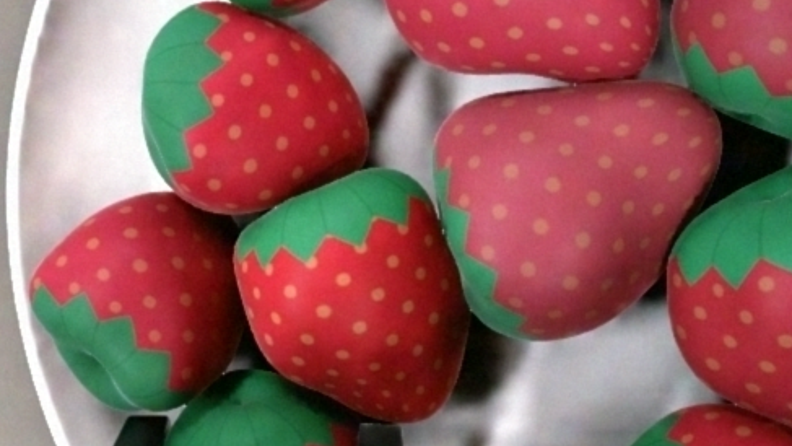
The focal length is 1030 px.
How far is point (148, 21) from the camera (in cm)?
17.8
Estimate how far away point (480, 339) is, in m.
0.162
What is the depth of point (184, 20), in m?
0.148
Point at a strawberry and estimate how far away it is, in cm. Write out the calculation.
Pixel: (111, 316)
Edge pixels: (96, 211), (211, 384)
Size in pixels = √((211 − 96)² + (384 − 211)²) = 208 px
Real size ≈ 3.1 cm
Distance = focal length × real size / size in pixels = 1030 × 3.1 / 208 = 15.4 cm
